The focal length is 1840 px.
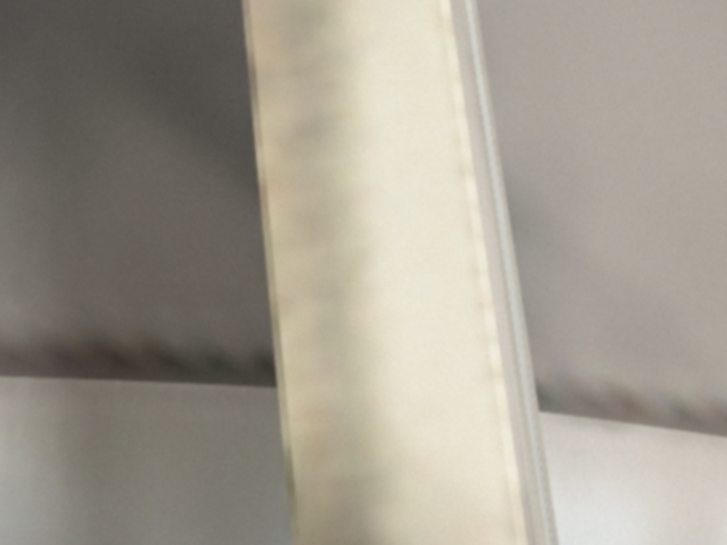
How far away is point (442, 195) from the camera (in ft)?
0.485

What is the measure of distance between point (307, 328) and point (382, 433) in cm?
1.1

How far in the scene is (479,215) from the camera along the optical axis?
5.79 inches

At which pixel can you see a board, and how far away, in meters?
(473, 534), 0.136 meters

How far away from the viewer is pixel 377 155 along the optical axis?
0.492 ft

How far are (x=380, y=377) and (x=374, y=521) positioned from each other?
0.011 metres

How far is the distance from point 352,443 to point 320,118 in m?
0.028

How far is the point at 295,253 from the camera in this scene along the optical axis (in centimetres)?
14.8

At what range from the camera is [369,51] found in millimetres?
154

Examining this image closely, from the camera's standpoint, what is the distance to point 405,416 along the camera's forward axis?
5.54 inches

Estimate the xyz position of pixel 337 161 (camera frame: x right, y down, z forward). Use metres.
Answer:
(-0.002, -0.009, 0.150)

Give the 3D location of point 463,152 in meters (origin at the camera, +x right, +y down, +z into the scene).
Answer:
(0.008, -0.010, 0.149)

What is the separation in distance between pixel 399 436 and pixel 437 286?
0.50 inches

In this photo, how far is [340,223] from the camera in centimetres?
14.8

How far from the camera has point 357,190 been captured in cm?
14.9
